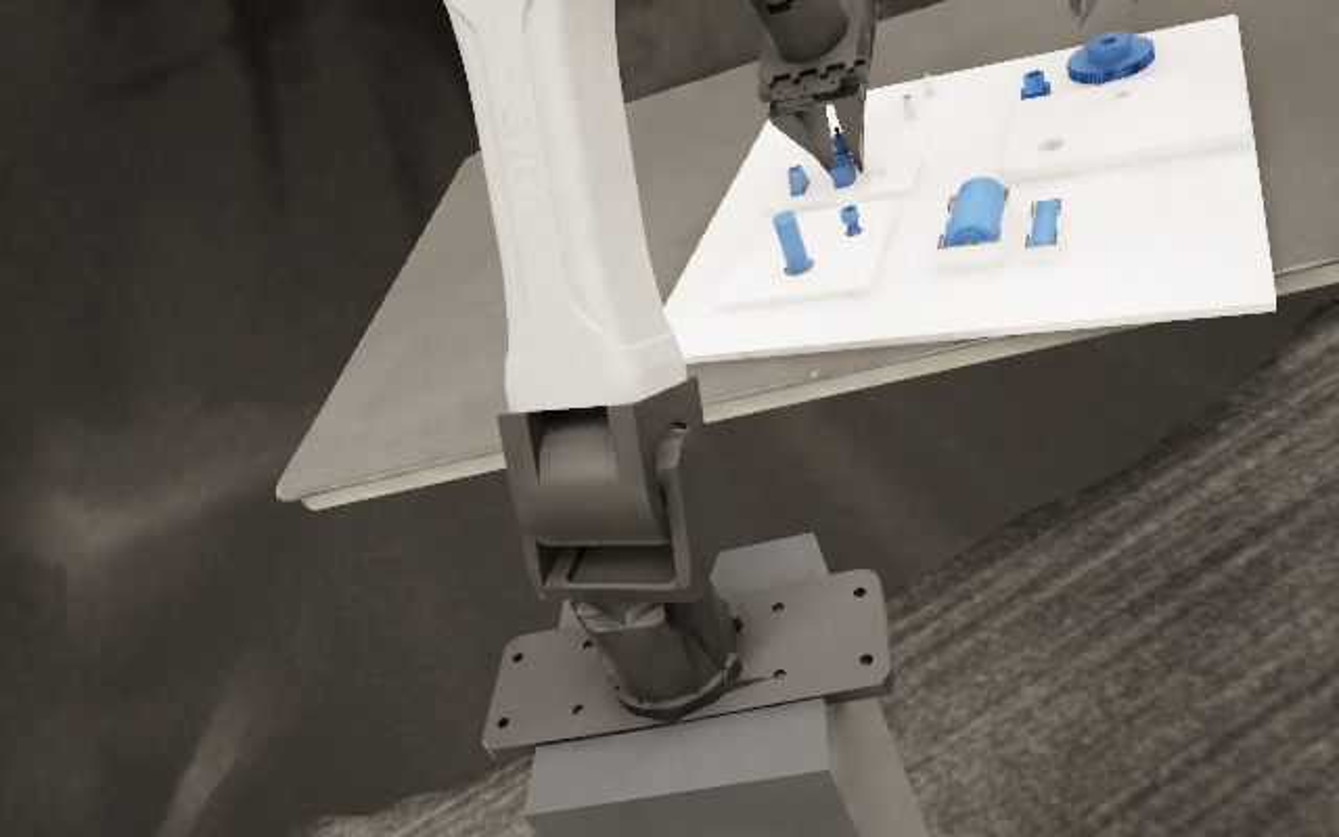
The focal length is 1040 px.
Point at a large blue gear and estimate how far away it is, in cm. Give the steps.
Pixel: (1126, 49)
Edges: (1069, 57), (1154, 57)
Span in the image = 1154 - 1069 = 85 px
True span ~ 6.4 cm
Depth = focal length * true span / span in the image = 1040 * 6.4 / 85 = 78.3 cm
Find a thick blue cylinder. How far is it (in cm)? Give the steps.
Pixel: (980, 201)
Edges: (952, 207), (1001, 221)
Span in the image = sqrt((1001 - 952)**2 + (221 - 207)**2) = 51 px
True span ~ 3.3 cm
Depth = focal length * true span / span in the image = 1040 * 3.3 / 51 = 67.3 cm
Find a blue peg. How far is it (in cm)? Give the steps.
Pixel: (793, 252)
Edges: (782, 213), (801, 271)
Span in the image = sqrt((801 - 782)**2 + (271 - 213)**2) = 61 px
True span ~ 4.3 cm
Depth = focal length * true span / span in the image = 1040 * 4.3 / 61 = 73.3 cm
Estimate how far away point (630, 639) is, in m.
0.449
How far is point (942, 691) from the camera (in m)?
1.315
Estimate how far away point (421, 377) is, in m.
0.824
